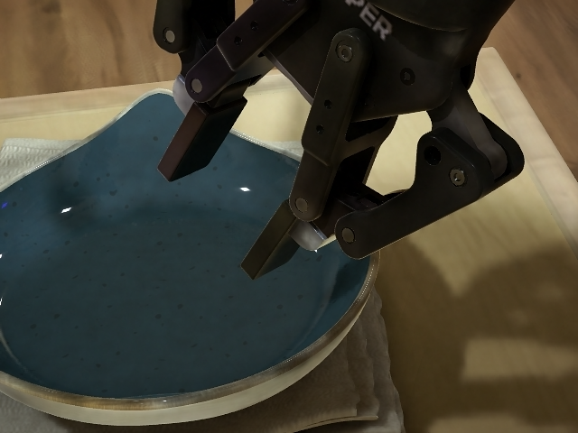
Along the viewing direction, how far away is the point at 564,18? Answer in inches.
Roughly 81.8 in.
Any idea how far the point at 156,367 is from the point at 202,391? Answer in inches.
Roughly 2.5 in.
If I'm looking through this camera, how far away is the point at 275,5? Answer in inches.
Roughly 13.3 in.
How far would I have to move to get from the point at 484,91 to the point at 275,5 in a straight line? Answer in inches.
Roughly 13.0 in.
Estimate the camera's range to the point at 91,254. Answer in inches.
Roughly 20.1 in.
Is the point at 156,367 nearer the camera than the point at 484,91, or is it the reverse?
The point at 156,367.
